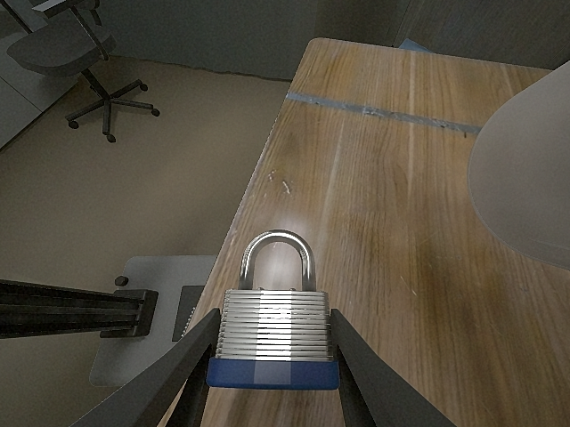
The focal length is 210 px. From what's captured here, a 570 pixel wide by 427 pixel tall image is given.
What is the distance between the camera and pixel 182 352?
0.229 ft

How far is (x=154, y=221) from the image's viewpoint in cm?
121.5

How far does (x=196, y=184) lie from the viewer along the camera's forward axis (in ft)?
4.369

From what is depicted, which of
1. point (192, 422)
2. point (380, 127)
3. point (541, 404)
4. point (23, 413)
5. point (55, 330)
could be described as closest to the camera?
point (192, 422)

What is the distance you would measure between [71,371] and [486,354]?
143.1 centimetres

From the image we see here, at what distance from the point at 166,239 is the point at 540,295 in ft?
4.384

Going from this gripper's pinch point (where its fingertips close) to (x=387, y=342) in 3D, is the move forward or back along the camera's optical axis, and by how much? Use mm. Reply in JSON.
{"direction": "forward", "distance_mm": 100}

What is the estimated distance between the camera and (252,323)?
0.304 ft

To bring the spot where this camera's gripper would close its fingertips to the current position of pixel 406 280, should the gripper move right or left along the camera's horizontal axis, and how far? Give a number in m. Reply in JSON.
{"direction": "right", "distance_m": 0.140}

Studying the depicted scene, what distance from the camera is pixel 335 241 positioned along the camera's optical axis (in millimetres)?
251

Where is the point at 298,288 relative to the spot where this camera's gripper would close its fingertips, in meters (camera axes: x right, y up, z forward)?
(0.020, -0.030, 0.122)

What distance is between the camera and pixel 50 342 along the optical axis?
946 mm

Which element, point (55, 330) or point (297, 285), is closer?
point (297, 285)

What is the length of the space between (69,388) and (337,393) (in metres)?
1.309

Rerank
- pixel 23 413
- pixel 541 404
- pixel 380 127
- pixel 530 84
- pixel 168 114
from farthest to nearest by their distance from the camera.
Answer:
pixel 168 114
pixel 23 413
pixel 530 84
pixel 380 127
pixel 541 404

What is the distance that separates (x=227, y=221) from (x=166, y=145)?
791 millimetres

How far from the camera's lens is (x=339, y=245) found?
0.817 feet

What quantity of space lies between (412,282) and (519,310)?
0.108 m

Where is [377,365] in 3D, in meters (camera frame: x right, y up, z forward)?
(0.029, -0.047, 0.065)

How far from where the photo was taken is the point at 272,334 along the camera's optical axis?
9.0cm

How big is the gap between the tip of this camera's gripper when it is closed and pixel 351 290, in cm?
14.7

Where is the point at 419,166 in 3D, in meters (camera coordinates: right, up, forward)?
(0.196, 0.068, 0.302)

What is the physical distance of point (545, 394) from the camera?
18.7 cm

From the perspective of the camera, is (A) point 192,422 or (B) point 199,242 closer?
(A) point 192,422

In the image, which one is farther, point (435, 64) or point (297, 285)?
point (435, 64)

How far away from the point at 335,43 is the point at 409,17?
1372 mm

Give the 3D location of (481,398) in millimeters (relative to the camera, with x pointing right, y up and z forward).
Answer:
(176, -166, 185)
